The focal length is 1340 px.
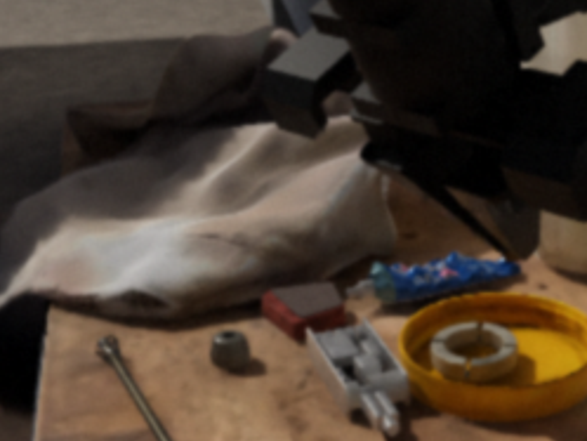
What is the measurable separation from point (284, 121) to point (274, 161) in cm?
15.3

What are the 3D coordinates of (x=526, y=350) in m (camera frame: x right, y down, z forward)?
(0.108, 0.060, 0.615)

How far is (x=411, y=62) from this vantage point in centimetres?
49.6

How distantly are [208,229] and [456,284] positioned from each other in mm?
130

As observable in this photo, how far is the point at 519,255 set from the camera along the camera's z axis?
57.3cm

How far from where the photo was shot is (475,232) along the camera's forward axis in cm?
57.7

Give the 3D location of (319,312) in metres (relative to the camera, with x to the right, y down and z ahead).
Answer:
(0.012, 0.044, 0.645)

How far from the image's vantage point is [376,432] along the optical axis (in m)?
0.565

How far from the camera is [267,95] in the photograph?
1.926 ft

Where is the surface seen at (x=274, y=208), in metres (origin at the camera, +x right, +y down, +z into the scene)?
(-0.010, -0.006, 0.704)

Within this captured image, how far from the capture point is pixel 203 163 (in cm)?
78.9

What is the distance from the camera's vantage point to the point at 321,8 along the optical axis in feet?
1.675

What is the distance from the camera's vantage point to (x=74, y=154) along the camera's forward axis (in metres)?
0.906

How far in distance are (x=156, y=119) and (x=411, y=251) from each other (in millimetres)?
209

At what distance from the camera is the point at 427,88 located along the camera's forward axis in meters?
0.503

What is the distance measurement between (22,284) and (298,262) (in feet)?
0.485

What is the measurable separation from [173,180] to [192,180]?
18mm

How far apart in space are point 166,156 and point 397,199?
14.8 cm
